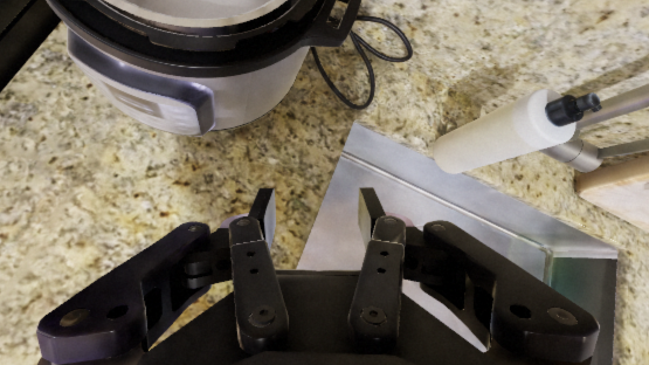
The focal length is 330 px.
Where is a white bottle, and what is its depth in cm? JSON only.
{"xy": [497, 138], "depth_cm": 37.9}
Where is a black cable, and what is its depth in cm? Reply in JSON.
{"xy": [354, 36], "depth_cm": 49.8}
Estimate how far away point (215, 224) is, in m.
0.396
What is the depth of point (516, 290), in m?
0.090
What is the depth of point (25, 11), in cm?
37.0
